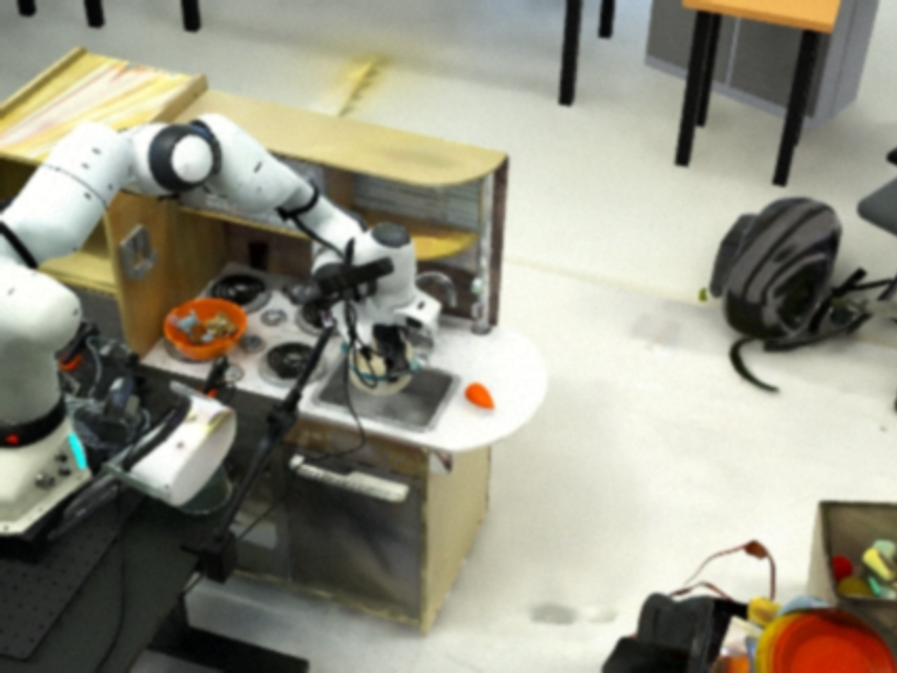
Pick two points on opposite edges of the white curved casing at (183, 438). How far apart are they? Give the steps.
Real span: about 18.5 cm
Endpoints: (140, 489), (216, 400)
Span in the image = sqrt((216 - 140)^2 + (489 - 400)^2) = 117 px
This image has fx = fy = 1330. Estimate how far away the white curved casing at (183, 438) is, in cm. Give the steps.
Depth = focal length * real span / span in the image = 1330 * 18.5 / 117 = 210.3 cm
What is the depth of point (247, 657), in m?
2.697
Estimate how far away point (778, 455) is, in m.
3.332
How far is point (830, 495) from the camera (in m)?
3.233
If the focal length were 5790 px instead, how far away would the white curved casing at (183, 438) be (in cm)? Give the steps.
Depth = focal length * real span / span in the image = 5790 * 18.5 / 117 = 915.5 cm
